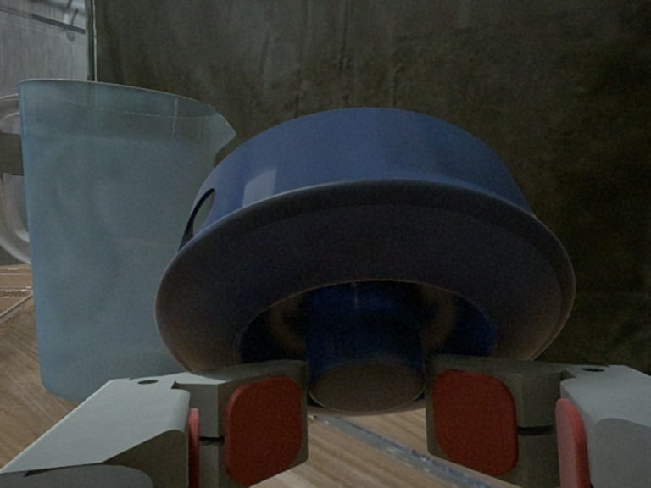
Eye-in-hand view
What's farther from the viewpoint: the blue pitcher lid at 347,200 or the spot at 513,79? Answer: The spot at 513,79, it's more distant.
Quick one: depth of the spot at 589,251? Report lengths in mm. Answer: 497 millimetres, roughly.
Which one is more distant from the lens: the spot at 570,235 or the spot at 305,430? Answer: I think the spot at 570,235.
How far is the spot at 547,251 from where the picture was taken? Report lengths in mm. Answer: Its depth is about 137 millimetres.
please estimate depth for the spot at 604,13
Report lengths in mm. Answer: That's 479 millimetres.
